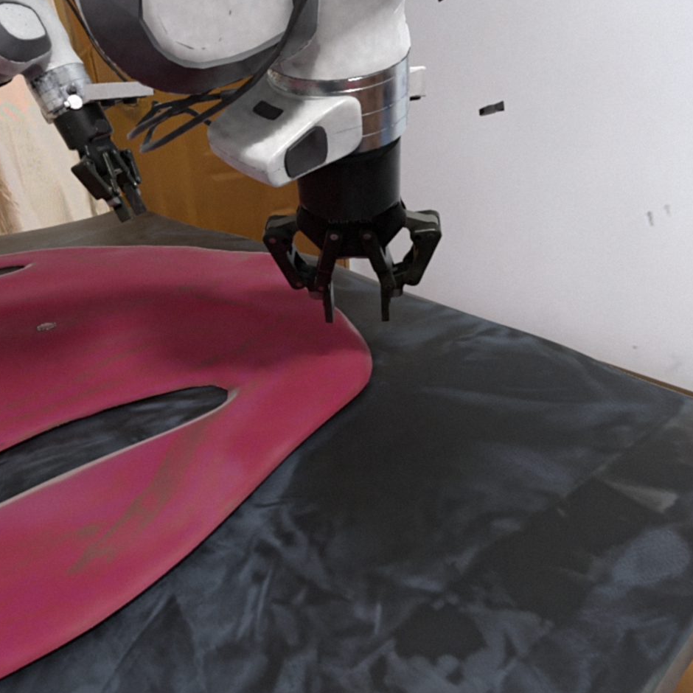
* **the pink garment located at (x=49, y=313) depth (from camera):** 27.3 inches
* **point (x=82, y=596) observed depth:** 12.2 inches
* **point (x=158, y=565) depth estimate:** 12.9 inches
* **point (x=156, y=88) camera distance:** 11.3 inches
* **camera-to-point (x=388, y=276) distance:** 18.1 inches
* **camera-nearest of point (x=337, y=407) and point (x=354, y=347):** point (x=337, y=407)
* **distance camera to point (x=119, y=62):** 10.7 inches
